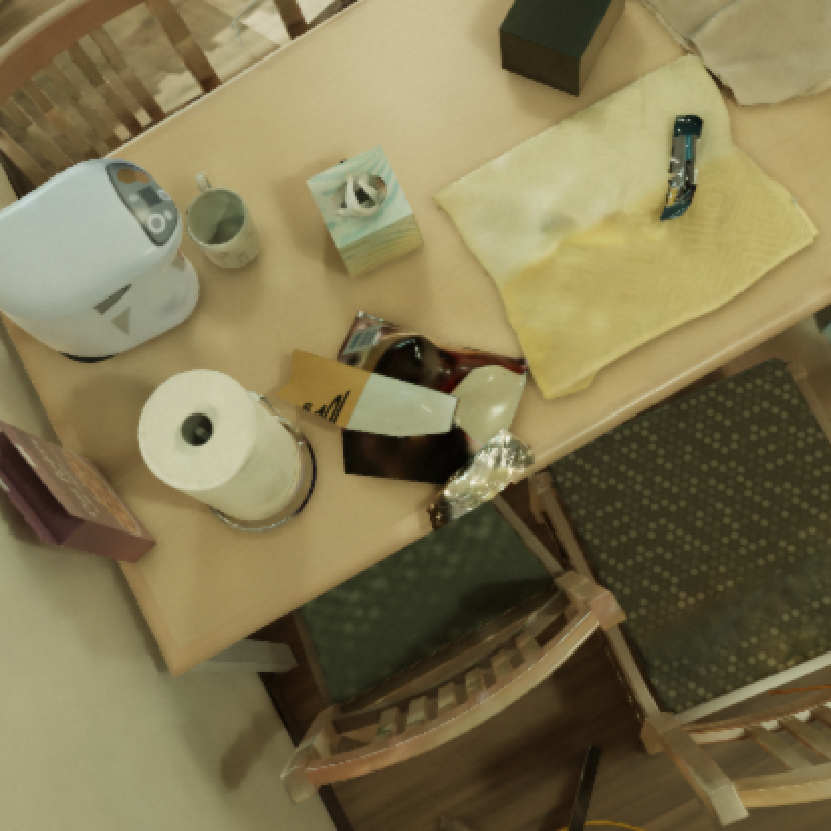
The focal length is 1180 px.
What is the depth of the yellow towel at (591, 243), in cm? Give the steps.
Actual size ≈ 37.7 cm
Edges: (502, 294), (748, 156)
Size in pixels = √((748 - 502)² + (294 - 156)²) = 282 px
Depth = focal length · actual size / size in pixels = 1180 · 37.7 / 282 = 157.8 cm
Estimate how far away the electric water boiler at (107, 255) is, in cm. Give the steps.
Actual size ≈ 26.8 cm
Edges: (9, 316), (179, 211)
Size in pixels = √((179 - 9)² + (316 - 211)²) = 200 px
Depth = focal length · actual size / size in pixels = 1180 · 26.8 / 200 = 158.1 cm
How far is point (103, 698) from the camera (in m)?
1.434
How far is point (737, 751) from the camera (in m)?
2.146
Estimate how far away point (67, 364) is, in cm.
177.8
